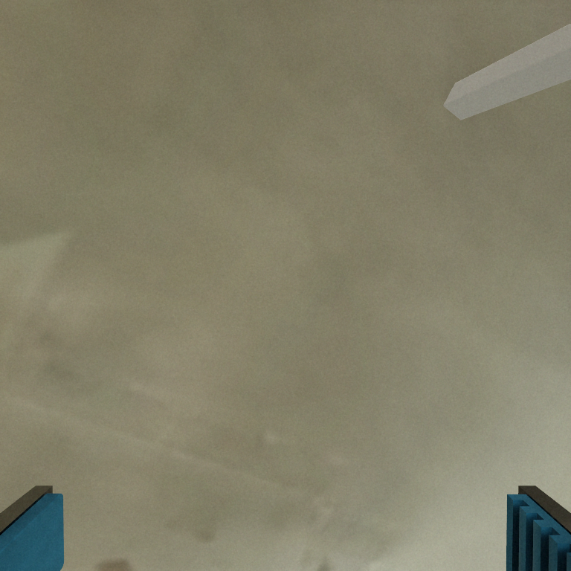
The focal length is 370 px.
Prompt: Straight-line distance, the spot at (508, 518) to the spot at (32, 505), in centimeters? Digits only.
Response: 9.4

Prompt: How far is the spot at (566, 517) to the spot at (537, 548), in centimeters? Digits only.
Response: 0.8

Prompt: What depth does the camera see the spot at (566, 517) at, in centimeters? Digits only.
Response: 6.7

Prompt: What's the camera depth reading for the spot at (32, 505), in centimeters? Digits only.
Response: 7.1

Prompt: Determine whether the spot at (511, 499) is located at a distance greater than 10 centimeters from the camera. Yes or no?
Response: no

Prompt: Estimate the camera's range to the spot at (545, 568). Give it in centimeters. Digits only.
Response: 6.5

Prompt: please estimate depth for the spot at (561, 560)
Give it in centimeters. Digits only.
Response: 6.1

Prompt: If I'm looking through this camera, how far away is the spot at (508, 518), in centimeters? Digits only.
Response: 7.5

